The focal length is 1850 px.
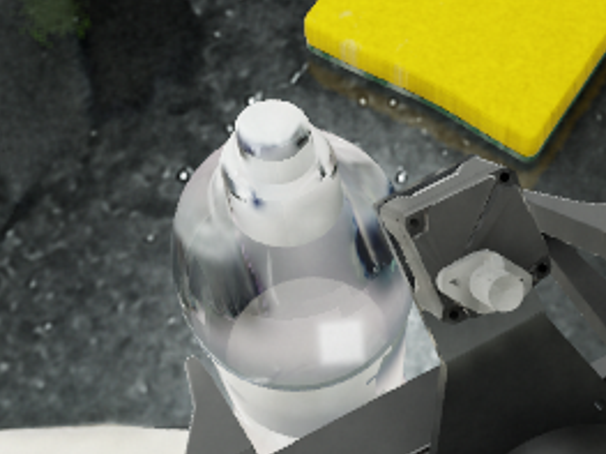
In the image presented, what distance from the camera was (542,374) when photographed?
408mm

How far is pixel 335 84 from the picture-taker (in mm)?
757

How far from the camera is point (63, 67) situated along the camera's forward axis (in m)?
0.77

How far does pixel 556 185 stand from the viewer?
72.8cm

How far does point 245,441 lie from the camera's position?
1.434 feet

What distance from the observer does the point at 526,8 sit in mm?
743

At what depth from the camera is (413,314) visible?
70.6 centimetres

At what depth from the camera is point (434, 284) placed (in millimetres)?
369
